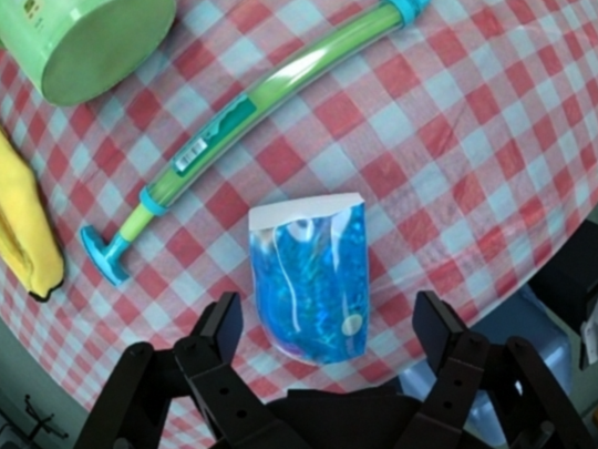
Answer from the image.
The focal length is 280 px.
Is the green toy water pump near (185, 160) right of the gripper or left of it? Answer: Left.
If the jaws kept going straight ahead, would they pass within 0.4 in of the blue plastic pack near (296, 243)? True or false? Answer: False.
How much further along its pointing direction must the tool tip go to reach the level of the green toy water pump? Answer: 3 in.
